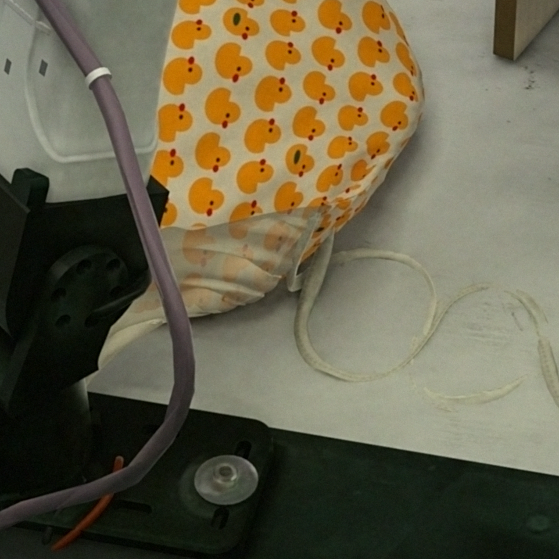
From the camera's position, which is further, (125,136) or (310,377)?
(310,377)

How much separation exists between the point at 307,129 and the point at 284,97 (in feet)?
0.058

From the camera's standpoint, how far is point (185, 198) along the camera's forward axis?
0.887 m

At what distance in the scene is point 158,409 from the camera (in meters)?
0.831

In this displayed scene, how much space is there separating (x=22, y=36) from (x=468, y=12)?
0.408 metres

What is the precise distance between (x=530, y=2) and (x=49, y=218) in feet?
1.259

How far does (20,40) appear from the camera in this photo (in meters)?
0.695

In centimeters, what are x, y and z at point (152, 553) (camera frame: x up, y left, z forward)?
(-10.6, 4.9, 78.4)

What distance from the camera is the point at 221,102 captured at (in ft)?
2.969

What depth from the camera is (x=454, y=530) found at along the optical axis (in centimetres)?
79.9

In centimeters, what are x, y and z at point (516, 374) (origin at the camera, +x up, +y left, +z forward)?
(-4.1, -10.2, 86.5)

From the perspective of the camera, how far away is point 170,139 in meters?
0.895

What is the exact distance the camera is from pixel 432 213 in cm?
94.1

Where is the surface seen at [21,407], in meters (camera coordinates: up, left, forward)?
(-0.047, 0.095, 0.743)

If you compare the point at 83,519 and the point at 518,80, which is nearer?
the point at 83,519

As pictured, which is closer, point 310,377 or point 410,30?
point 310,377

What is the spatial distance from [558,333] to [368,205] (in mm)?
119

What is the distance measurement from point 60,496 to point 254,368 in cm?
17.5

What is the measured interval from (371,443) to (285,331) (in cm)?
7.6

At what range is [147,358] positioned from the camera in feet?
2.893

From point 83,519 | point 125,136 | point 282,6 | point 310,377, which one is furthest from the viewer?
point 282,6

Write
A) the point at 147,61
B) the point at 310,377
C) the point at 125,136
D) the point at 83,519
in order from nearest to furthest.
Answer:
the point at 125,136
the point at 147,61
the point at 83,519
the point at 310,377

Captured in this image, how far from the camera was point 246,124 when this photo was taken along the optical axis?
2.968ft
